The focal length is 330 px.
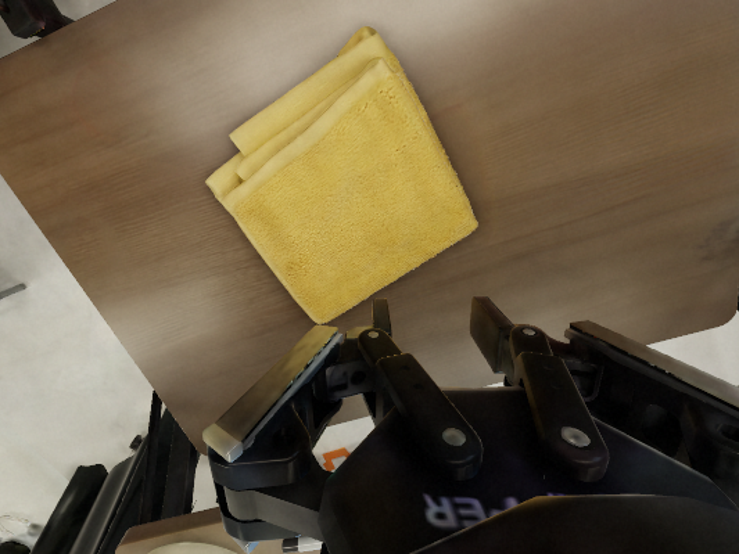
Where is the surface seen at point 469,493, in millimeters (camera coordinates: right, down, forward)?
(20, 43, 66)

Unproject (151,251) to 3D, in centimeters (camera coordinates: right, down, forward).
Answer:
(-21.5, -2.6, 31.2)

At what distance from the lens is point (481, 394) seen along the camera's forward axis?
3.76 inches

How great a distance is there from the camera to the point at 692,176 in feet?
0.982

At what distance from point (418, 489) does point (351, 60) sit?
273mm

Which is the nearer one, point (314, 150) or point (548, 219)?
point (314, 150)

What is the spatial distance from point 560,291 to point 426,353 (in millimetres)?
150

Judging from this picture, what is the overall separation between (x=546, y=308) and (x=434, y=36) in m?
0.270

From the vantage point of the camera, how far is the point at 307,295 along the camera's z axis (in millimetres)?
313

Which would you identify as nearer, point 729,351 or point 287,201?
point 287,201

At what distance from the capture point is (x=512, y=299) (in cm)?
34.0

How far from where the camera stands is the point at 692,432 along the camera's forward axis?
8.2 cm

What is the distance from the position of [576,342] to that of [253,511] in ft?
0.370

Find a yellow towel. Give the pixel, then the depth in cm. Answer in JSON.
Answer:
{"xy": [357, 143], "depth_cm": 26.2}

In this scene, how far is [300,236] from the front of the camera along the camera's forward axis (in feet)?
0.953

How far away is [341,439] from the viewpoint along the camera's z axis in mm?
1361

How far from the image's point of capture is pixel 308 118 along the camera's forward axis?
0.851ft

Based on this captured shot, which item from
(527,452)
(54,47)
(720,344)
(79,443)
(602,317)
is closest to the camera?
(527,452)
